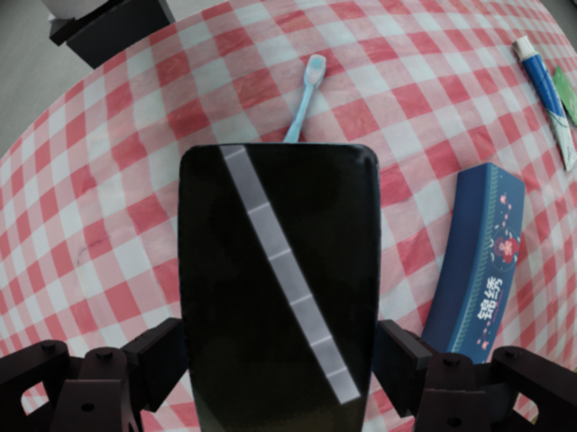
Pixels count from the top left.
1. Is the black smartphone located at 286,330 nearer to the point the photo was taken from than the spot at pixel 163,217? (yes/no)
yes
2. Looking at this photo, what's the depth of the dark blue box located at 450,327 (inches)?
About 5.9 in.
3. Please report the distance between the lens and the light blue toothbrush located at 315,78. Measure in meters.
0.181 m or so.
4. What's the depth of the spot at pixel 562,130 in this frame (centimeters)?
18.5 cm from the camera.
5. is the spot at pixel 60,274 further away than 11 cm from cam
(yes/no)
yes
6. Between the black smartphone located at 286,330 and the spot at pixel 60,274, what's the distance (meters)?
Close to 0.243 m.
